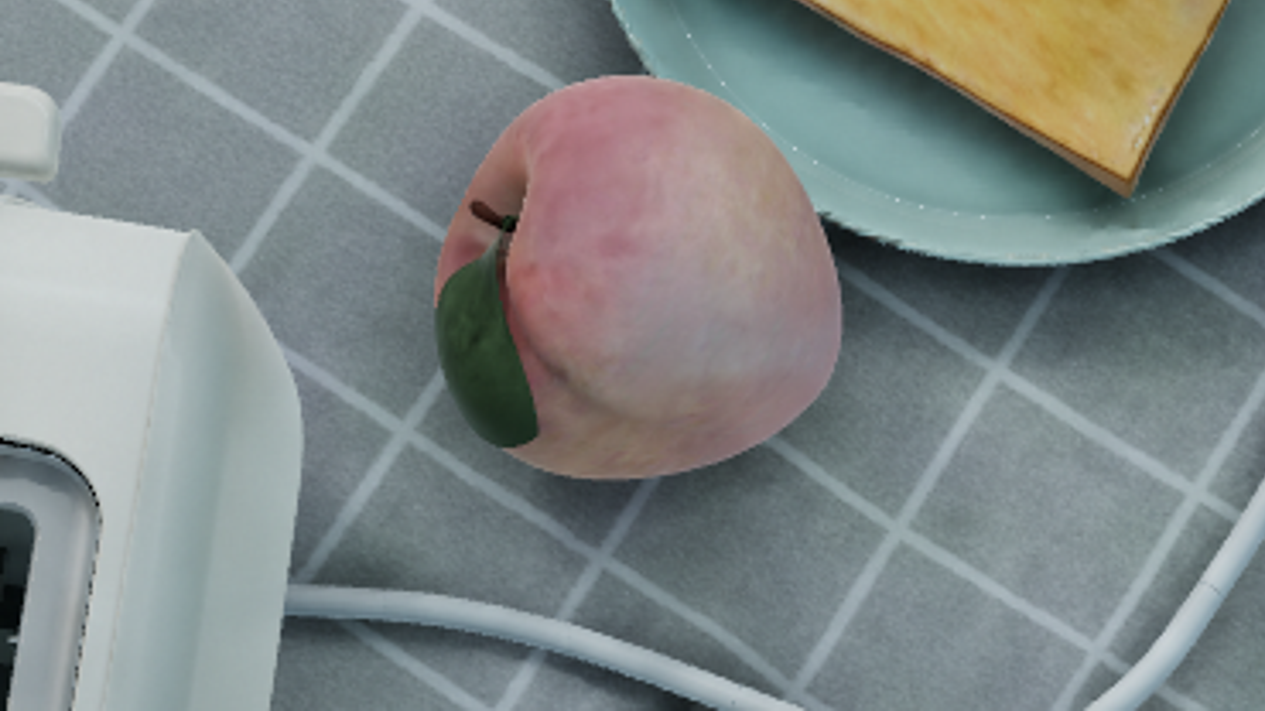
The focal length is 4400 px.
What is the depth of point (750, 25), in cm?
91.8
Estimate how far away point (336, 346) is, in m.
0.898
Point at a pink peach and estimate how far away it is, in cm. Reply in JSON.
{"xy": [661, 326], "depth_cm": 83.1}
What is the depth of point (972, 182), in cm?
91.4
